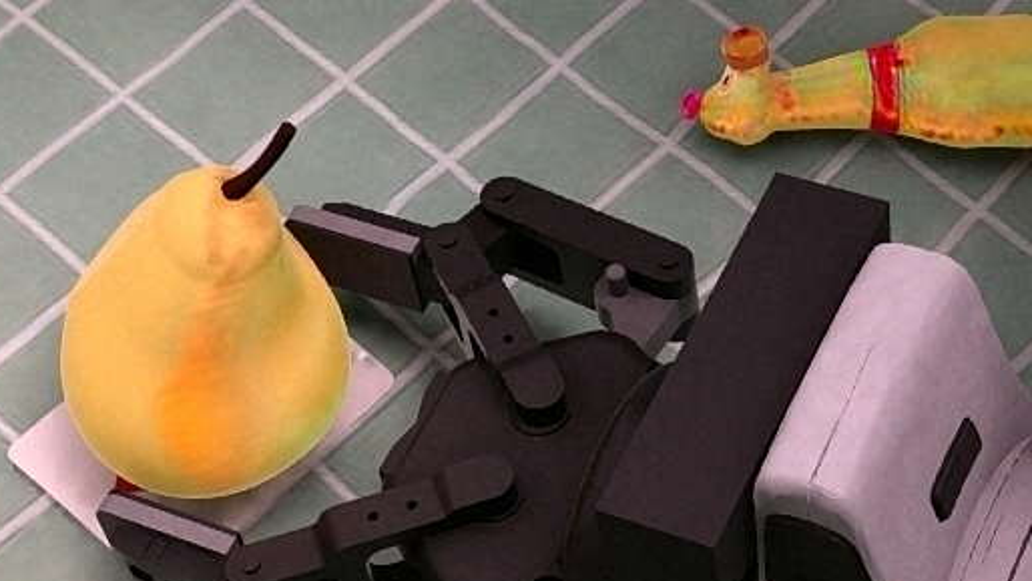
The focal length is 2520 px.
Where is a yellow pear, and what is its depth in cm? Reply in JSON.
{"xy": [153, 370], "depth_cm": 57.8}
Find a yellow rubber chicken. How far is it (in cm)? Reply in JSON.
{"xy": [948, 97], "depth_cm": 67.7}
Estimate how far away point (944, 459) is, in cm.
49.6
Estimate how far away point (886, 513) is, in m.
0.480
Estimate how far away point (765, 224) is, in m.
0.518
